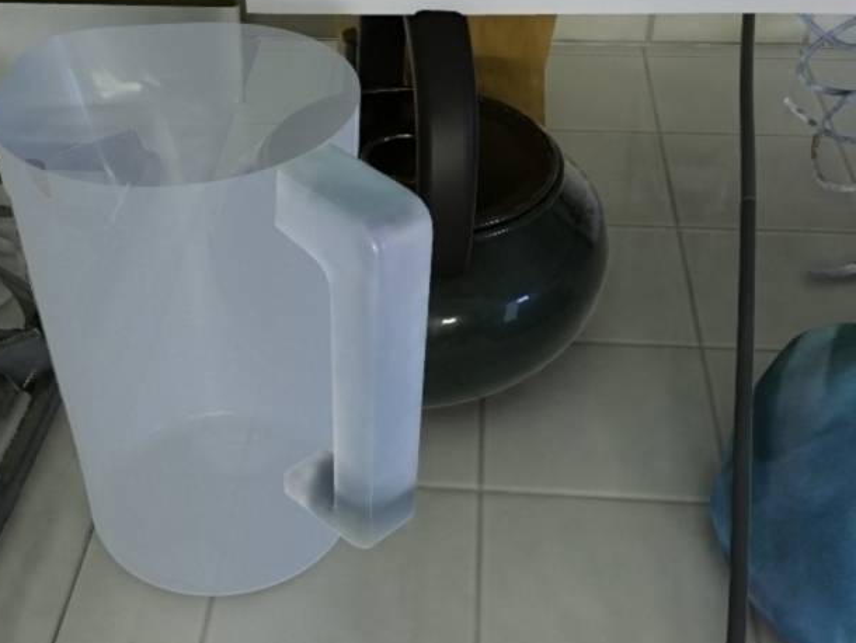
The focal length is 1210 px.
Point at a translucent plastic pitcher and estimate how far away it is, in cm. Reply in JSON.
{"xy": [170, 226], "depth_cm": 38.3}
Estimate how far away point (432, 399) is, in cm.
57.4
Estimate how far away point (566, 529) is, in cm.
53.3
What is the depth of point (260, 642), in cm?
49.3
